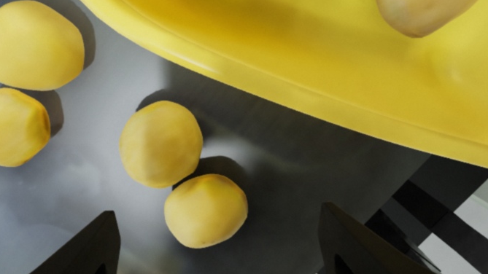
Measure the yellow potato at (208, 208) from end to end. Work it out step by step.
Actual size ≈ 4.5 cm
Edges: (169, 228), (243, 191)
Size in pixels = √((243 − 169)² + (228 − 191)²) = 83 px
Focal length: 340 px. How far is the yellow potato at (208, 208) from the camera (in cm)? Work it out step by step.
Depth = focal length × actual size ÷ size in pixels = 340 × 4.5 ÷ 83 = 18.4 cm
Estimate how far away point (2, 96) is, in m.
0.168
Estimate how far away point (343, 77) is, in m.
0.142
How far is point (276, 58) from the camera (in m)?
0.138
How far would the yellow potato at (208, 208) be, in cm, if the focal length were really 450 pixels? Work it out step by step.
Depth = focal length × actual size ÷ size in pixels = 450 × 4.5 ÷ 83 = 24.4 cm
